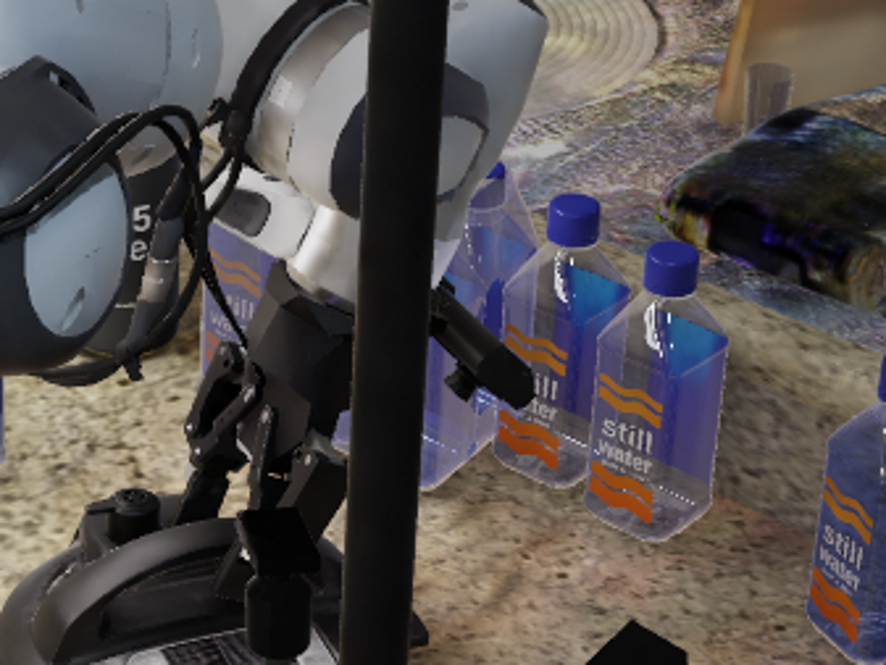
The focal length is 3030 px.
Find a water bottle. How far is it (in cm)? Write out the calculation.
Pixel: (666, 442)
Edges: (641, 538), (675, 242)
Size in pixels = √((675 − 641)² + (538 − 242)²) = 298 px
True size ≈ 18.2 cm
Depth = focal length × true size / size in pixels = 3030 × 18.2 / 298 = 185.1 cm
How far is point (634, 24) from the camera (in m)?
2.160
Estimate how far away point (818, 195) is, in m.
1.821
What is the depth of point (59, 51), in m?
1.174
